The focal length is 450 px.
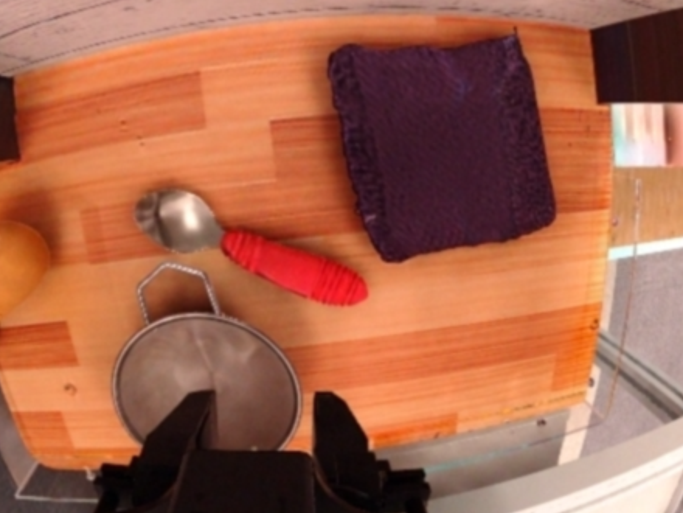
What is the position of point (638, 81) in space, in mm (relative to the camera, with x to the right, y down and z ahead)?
(159, -93, 192)

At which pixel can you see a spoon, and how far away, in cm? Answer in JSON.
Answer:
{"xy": [286, 269], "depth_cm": 21.4}

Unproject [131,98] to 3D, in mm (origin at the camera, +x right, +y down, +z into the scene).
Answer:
(-102, -80, 197)

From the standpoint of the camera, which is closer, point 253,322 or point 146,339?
point 146,339

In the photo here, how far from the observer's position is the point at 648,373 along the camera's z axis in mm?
514

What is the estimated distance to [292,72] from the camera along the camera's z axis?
0.21m

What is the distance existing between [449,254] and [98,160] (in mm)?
192

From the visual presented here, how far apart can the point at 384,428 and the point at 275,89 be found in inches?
8.06

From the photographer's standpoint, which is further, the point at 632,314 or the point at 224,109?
the point at 632,314

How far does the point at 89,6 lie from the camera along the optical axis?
12.6 centimetres

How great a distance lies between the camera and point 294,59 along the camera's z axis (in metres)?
0.20

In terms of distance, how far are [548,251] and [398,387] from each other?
0.12m

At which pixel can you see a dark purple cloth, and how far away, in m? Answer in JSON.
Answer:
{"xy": [452, 137], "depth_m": 0.214}

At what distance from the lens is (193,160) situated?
0.689ft

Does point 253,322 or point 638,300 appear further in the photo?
point 638,300

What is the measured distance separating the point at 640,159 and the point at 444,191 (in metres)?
0.15

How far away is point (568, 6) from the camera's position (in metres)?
0.18

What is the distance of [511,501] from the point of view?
32.8cm

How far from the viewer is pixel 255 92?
20.6 centimetres
